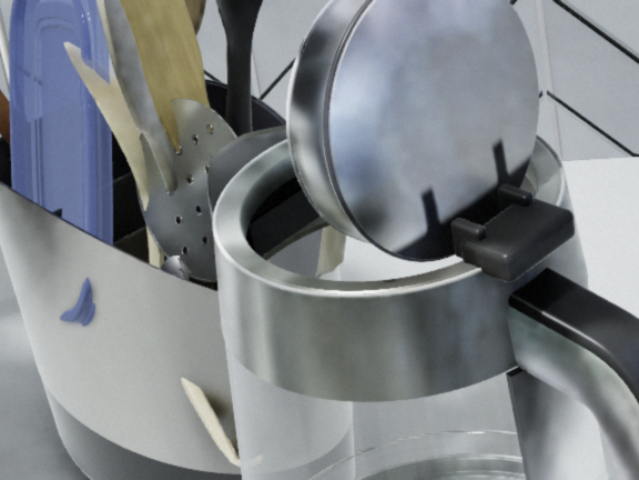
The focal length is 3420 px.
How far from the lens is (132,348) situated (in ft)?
4.768

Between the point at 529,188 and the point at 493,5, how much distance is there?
0.105m

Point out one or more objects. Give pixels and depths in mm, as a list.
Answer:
- cream rice paddle (129,145): 1429 mm

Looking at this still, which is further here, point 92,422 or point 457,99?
point 92,422

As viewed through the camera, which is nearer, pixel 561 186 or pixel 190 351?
pixel 561 186

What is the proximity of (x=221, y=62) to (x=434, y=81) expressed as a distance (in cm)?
52.8

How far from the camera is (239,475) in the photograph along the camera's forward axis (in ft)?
4.823

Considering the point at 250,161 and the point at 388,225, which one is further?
the point at 250,161

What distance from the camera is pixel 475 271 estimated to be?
1210 millimetres

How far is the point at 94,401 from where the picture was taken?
58.98 inches

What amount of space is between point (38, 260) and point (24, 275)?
0.026 metres

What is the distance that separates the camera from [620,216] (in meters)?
1.678

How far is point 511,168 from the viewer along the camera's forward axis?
124.4 centimetres

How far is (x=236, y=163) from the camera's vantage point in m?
1.309

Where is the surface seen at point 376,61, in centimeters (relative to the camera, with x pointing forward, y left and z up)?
(119.1, -2.0, 6.2)

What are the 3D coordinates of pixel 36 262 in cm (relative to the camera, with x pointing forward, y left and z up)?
(147.9, 12.3, -1.0)

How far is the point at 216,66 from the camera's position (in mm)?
1728

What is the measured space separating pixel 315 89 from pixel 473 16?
68 mm
